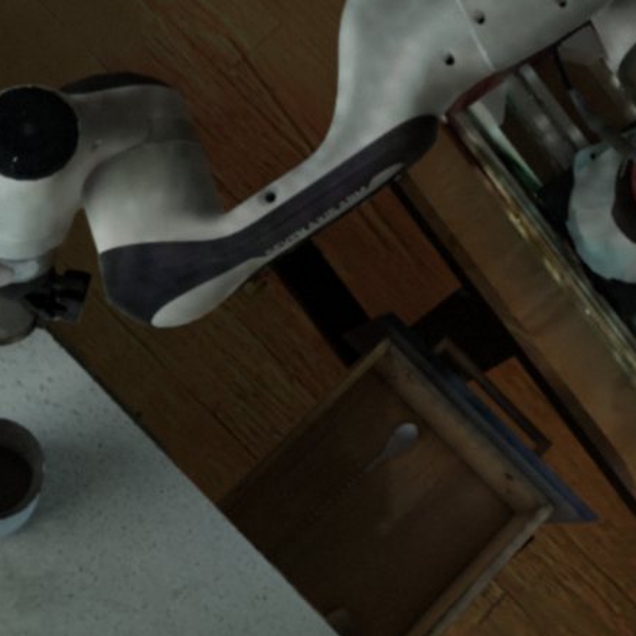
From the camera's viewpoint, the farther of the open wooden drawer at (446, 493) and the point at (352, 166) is the open wooden drawer at (446, 493).
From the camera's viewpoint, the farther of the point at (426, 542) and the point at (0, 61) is the point at (0, 61).
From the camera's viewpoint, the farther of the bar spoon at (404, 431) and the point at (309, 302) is the point at (309, 302).
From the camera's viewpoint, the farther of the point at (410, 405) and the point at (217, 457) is the point at (217, 457).
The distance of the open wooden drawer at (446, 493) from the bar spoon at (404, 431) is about 0.09m.
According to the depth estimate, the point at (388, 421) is 1.72m from the camera.
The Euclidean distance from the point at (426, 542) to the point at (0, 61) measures 1.12m.
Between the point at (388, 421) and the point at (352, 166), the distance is 0.77m.
